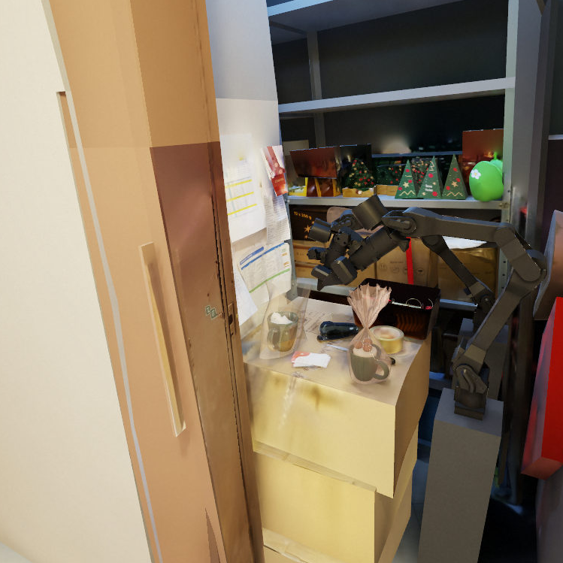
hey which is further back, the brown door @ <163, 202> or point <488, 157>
point <488, 157>
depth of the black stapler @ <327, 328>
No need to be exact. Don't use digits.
one hundred thirty-five centimetres
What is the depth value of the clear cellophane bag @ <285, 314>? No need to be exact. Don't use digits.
one hundred thirteen centimetres
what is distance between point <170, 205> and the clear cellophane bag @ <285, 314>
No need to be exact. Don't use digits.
forty-four centimetres
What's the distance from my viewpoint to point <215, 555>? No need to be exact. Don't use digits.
one hundred eighteen centimetres
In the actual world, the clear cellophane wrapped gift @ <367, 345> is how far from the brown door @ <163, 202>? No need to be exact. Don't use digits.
sixty-one centimetres
